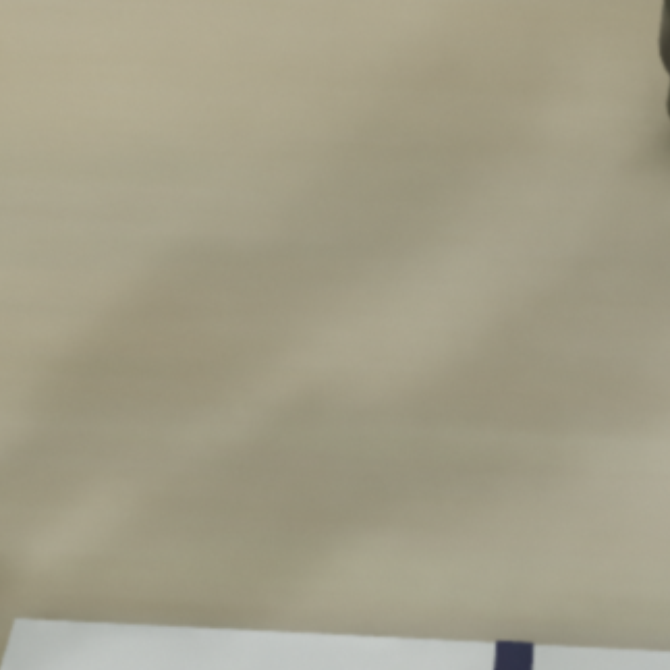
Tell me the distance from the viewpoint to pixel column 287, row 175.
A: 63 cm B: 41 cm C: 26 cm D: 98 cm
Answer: C: 26 cm
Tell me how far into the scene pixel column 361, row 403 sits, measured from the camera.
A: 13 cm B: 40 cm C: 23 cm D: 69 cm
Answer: C: 23 cm
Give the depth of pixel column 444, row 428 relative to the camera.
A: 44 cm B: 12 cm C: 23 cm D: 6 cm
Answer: C: 23 cm
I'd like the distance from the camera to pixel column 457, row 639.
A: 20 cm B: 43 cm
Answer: A: 20 cm
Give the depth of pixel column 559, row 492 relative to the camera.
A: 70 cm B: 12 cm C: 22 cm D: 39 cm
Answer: C: 22 cm
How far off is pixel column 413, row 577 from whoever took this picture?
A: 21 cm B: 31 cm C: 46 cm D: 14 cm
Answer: A: 21 cm
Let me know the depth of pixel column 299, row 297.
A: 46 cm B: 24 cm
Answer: B: 24 cm
